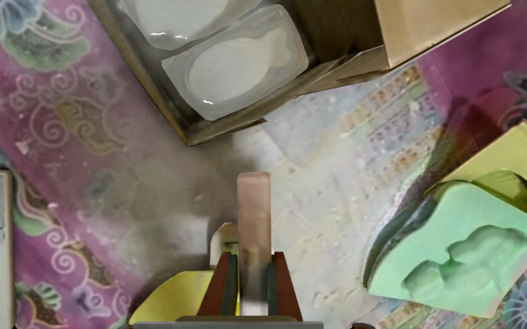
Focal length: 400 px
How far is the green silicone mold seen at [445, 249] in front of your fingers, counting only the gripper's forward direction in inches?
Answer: 3.6 in
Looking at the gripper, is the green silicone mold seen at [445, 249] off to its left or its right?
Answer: Right
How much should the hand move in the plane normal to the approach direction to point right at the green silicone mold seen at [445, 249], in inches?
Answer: Right 5.2 in; down 1.1 in
